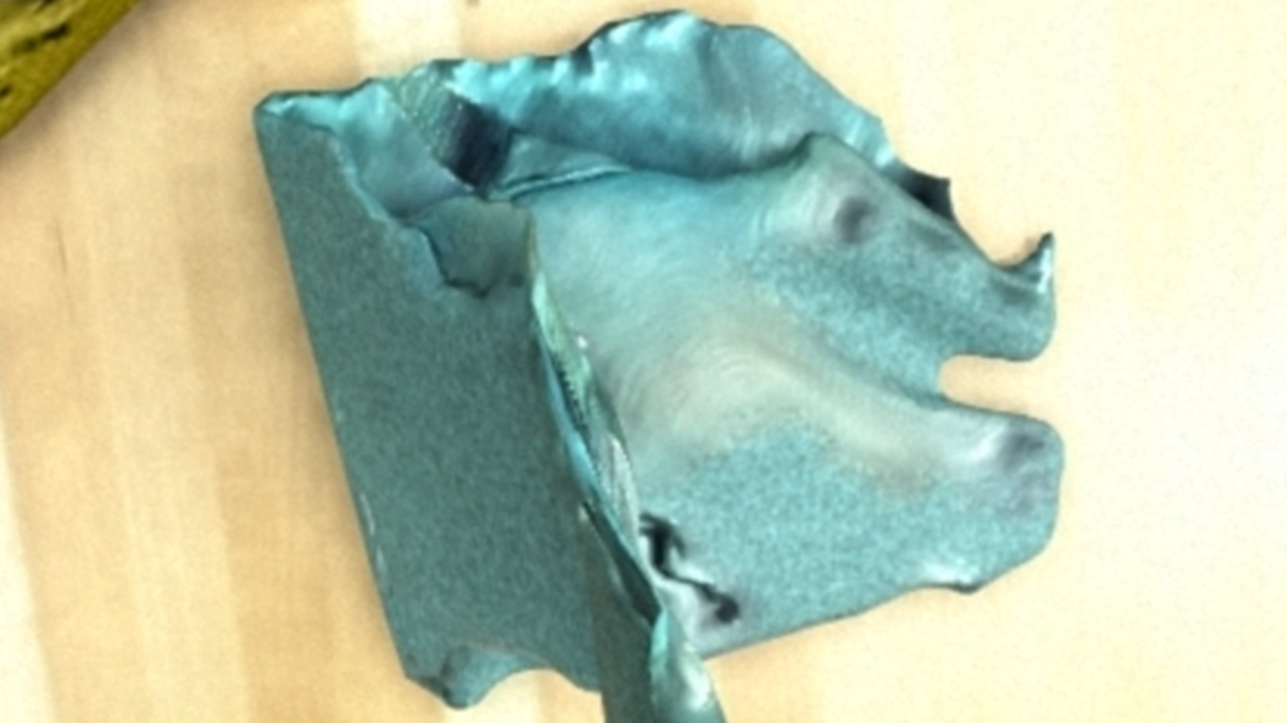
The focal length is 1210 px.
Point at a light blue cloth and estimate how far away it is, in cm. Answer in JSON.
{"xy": [546, 328], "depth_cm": 19.2}
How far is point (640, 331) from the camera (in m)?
0.321
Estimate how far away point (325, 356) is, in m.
0.307
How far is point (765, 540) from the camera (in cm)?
33.3
